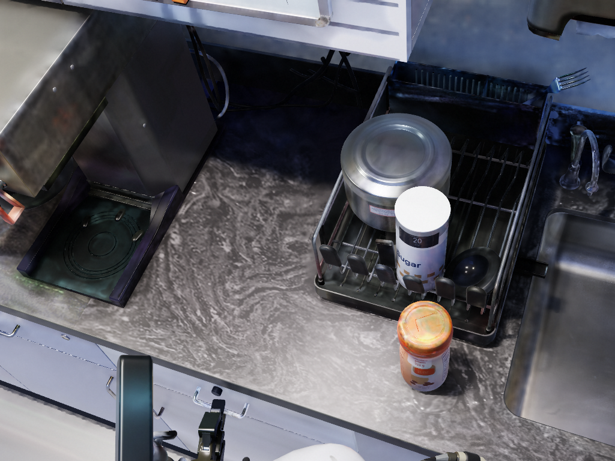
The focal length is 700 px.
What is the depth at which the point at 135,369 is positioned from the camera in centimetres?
69.9

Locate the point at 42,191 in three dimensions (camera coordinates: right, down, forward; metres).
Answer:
(-0.390, -0.058, 1.033)

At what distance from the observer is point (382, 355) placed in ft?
3.643

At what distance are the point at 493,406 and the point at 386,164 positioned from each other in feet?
1.293

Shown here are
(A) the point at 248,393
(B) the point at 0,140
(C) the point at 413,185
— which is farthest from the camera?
(A) the point at 248,393

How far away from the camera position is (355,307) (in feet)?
3.791

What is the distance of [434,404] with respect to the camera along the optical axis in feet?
3.468

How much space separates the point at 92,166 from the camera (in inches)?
50.42

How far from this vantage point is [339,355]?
1.120 metres

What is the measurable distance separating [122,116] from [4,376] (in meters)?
1.112

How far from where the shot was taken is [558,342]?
1.238 metres

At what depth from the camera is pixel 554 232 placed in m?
1.271

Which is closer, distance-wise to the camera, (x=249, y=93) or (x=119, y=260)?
(x=119, y=260)

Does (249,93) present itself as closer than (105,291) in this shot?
No

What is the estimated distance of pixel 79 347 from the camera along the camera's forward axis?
52.97 inches

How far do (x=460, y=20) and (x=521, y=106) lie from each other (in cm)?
17.4

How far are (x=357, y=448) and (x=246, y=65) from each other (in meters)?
0.770

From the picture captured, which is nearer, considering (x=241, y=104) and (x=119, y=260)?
(x=119, y=260)

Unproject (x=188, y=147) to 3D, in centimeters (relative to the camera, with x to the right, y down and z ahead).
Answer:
(-22.2, -15.5, 130.7)

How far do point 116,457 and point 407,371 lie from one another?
1.573 ft

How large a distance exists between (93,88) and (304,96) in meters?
0.529

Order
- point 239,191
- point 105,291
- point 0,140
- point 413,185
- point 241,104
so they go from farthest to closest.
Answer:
1. point 241,104
2. point 239,191
3. point 105,291
4. point 413,185
5. point 0,140

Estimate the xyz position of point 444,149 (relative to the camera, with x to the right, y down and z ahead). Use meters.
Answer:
(0.202, -0.120, 1.031)
